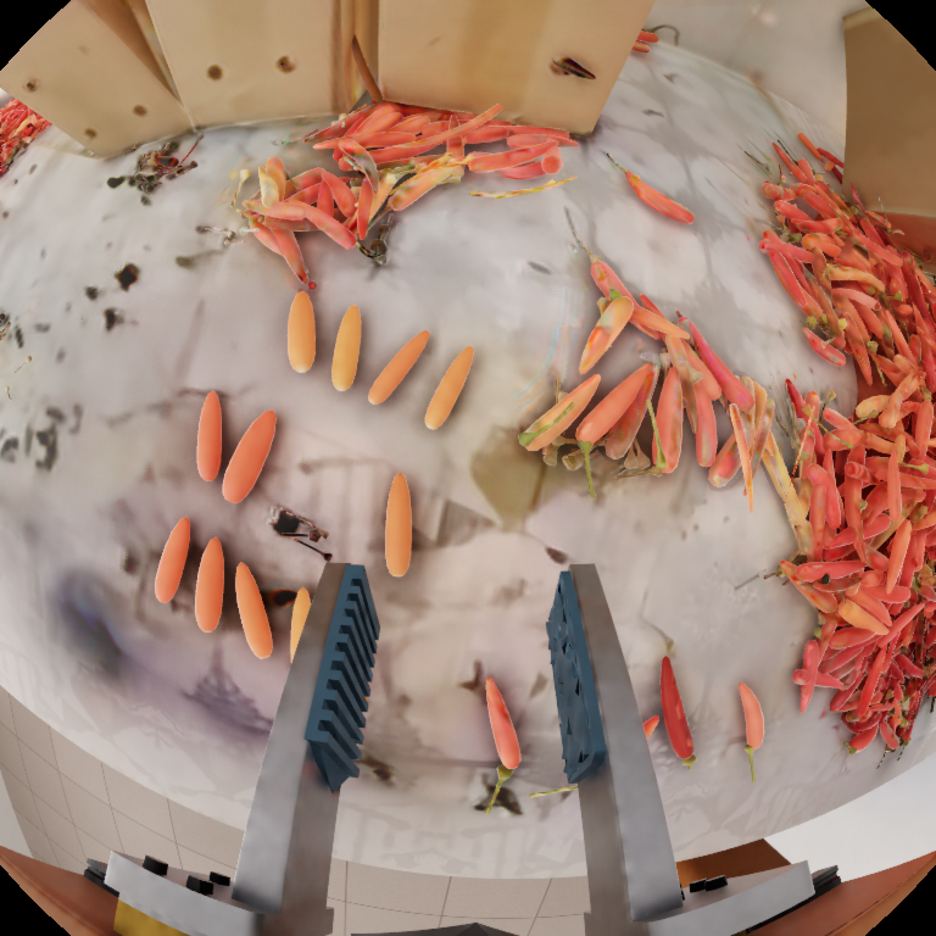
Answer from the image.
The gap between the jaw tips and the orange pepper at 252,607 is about one hundred twenty-nine millimetres.
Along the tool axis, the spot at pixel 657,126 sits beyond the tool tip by two hundred ninety-three millimetres.
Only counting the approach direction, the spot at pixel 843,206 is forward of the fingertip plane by two hundred forty-eight millimetres.
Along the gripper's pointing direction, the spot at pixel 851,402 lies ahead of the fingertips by one hundred forty-three millimetres.
